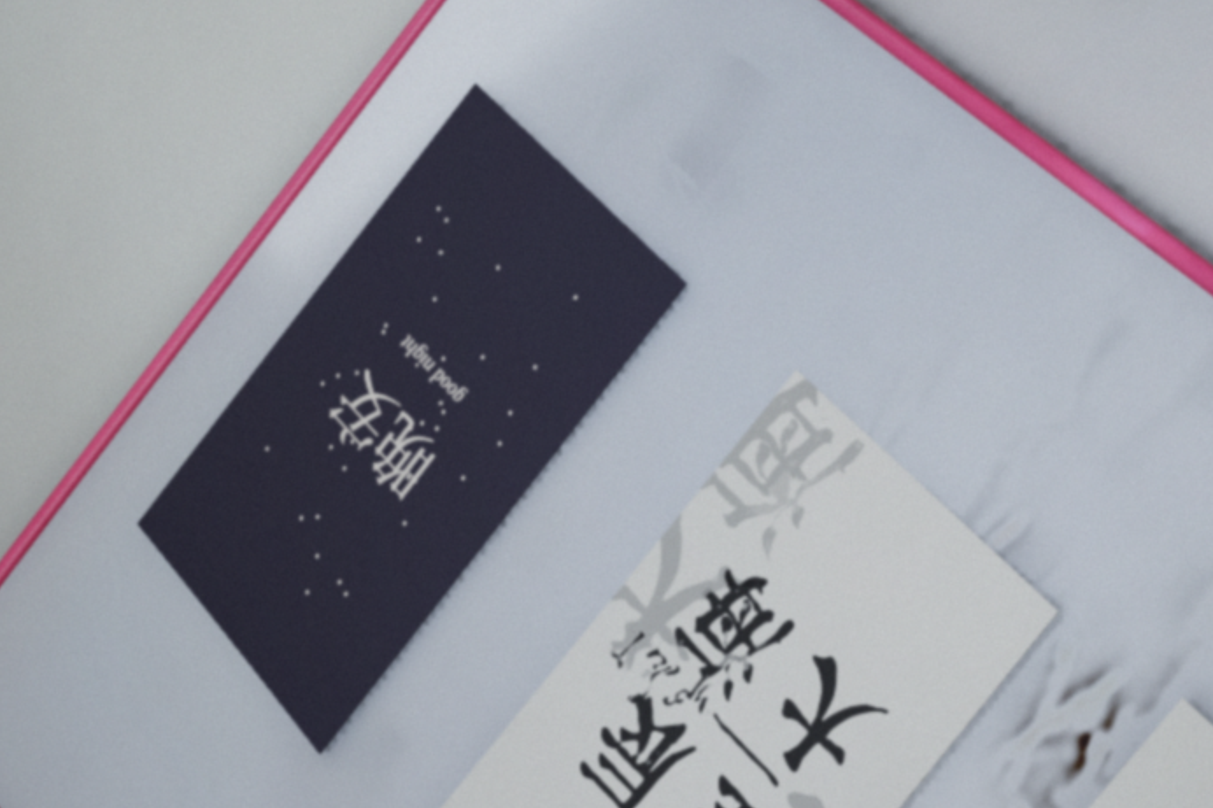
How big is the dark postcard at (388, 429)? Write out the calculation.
Real size: about 14.3 cm
Opposite edges: (227, 636), (581, 183)
Apparent size = sqrt((581 - 227)^2 + (636 - 183)^2) = 575 px
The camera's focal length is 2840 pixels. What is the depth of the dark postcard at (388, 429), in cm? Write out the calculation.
Distance from the camera = focal length * real size / apparent size = 2840 * 14.3 / 575 = 70.6 cm
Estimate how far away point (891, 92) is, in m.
0.66
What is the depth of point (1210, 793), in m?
0.57
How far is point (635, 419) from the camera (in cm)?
66.6
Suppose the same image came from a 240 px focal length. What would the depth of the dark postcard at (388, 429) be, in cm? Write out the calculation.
Distance from the camera = focal length * real size / apparent size = 240 * 14.3 / 575 = 6.0 cm
